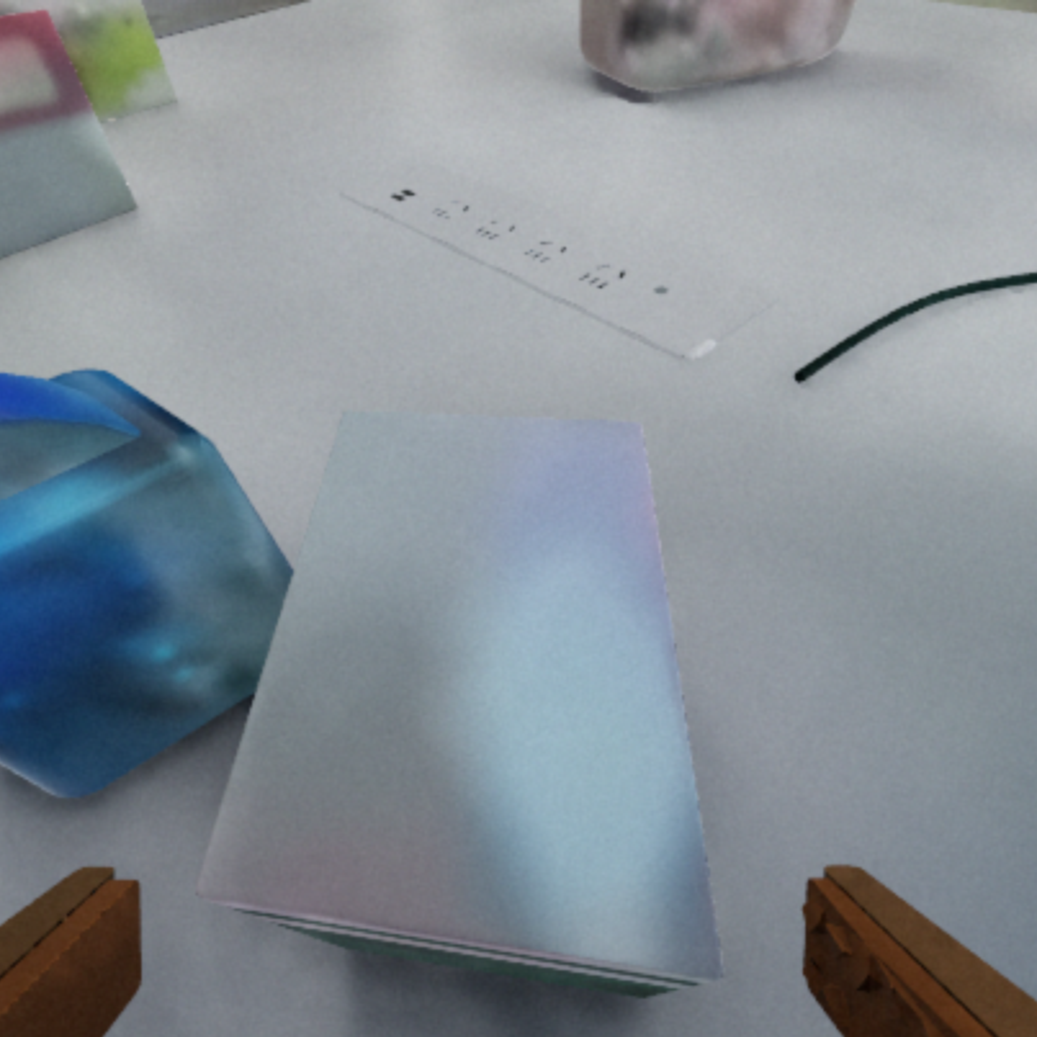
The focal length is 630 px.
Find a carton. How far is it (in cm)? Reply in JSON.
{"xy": [549, 816], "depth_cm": 8.8}
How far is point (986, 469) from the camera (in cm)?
22.6
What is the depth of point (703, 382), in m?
0.27
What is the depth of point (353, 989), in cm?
14.1
